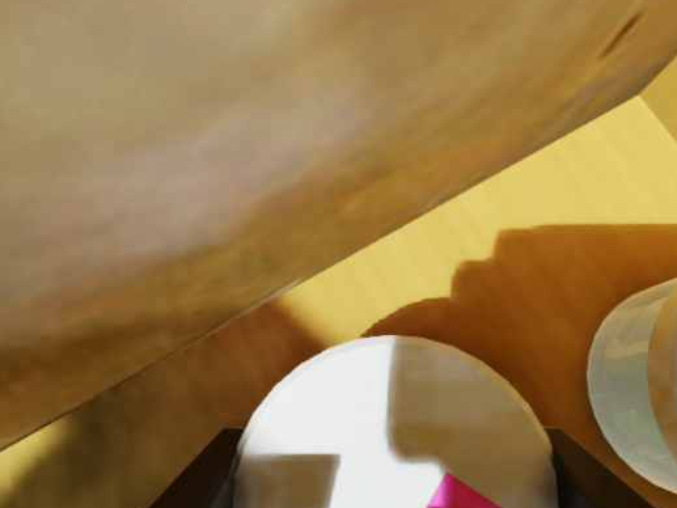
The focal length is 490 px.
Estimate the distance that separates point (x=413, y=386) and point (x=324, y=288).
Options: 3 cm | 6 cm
6 cm
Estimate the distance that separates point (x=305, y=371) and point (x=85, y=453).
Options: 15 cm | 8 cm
8 cm
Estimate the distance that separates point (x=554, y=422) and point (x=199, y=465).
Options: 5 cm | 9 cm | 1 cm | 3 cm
9 cm
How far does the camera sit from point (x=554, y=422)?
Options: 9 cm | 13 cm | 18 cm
13 cm
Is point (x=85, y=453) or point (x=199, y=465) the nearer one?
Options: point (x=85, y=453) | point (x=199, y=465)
point (x=199, y=465)
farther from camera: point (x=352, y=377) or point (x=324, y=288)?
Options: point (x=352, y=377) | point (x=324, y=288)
point (x=324, y=288)
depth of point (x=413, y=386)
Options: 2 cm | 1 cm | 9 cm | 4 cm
9 cm
